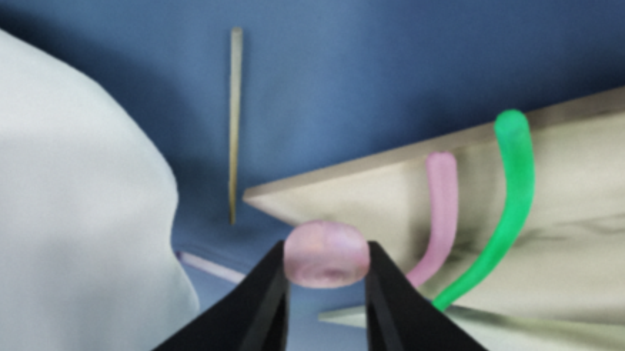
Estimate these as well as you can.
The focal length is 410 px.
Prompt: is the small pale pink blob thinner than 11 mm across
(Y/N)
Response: N

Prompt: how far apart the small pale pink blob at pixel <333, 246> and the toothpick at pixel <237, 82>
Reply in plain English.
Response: Straight-line distance, the small pale pink blob at pixel <333, 246> to the toothpick at pixel <237, 82>: 44 mm.

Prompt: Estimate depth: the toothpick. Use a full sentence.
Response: Relative to the camera, the toothpick sits at a depth of 92 mm.

